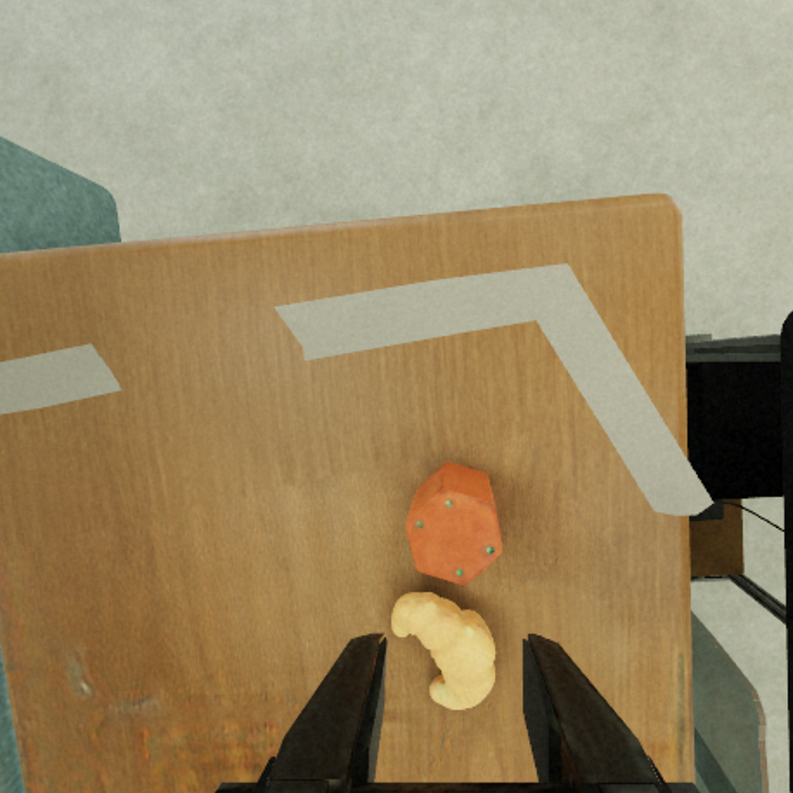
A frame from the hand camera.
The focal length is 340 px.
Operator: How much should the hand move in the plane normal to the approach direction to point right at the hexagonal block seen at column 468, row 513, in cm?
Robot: right by 1cm; up by 4cm
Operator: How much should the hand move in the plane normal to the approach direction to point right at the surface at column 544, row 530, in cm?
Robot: right by 5cm; up by 2cm
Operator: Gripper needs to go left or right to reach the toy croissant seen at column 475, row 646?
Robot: right
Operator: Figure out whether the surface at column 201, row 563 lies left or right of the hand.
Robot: left
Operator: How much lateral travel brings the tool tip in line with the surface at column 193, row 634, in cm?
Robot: left by 15cm
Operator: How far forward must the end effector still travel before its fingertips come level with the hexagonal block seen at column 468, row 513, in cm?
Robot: 3cm
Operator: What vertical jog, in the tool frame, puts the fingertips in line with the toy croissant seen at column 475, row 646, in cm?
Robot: down by 3cm
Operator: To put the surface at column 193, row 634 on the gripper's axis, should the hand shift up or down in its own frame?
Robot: down
